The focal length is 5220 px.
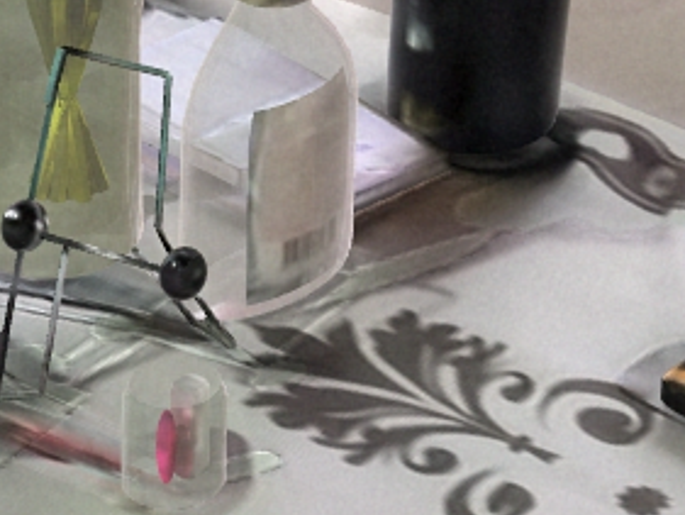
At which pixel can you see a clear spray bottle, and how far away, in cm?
[274,145], 195.5 cm

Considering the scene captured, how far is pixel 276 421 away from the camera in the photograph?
1.933 meters

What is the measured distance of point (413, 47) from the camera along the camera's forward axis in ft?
6.856

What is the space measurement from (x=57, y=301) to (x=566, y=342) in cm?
19.7

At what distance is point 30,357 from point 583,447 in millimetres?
213

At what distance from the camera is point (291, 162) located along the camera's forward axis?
6.447ft

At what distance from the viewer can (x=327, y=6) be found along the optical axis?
2214 millimetres

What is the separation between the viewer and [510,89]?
2090mm

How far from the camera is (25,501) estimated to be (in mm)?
1882

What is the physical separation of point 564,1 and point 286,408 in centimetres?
24.5

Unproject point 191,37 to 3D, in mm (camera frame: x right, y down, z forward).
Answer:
(-63, -91, 2163)

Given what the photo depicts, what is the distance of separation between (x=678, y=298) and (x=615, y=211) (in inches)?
2.74

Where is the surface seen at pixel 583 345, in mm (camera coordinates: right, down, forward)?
(92, 33, 1984)

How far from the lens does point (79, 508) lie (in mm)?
1879

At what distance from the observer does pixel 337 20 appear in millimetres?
2203
